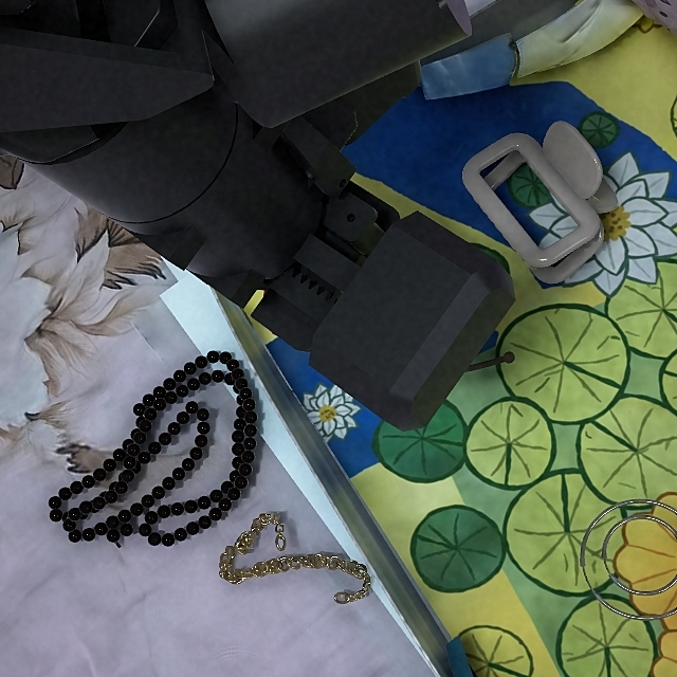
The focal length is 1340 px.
Estimate the camera's range to the large silver hoop at (587, 534).
[A] 29 cm
[B] 55 cm
[C] 199 cm
[D] 105 cm
-> [B] 55 cm
What is the depth value of the gold chain bracelet at (224, 564)?
[A] 120 cm
[B] 58 cm
[C] 251 cm
[D] 28 cm
-> [B] 58 cm
The small silver hoop at (666, 587) or the point at (443, 125): which one is nearer the camera?
[A] the point at (443, 125)
[B] the small silver hoop at (666, 587)
-> [B] the small silver hoop at (666, 587)
Quick one: depth of the point at (427, 461)?
[A] 18 cm
[B] 32 cm
[C] 58 cm
[D] 10 cm
-> [C] 58 cm
Please report the distance between the lens and the black bead necklace at (74, 514).
[A] 58 cm
[B] 102 cm
-> [A] 58 cm
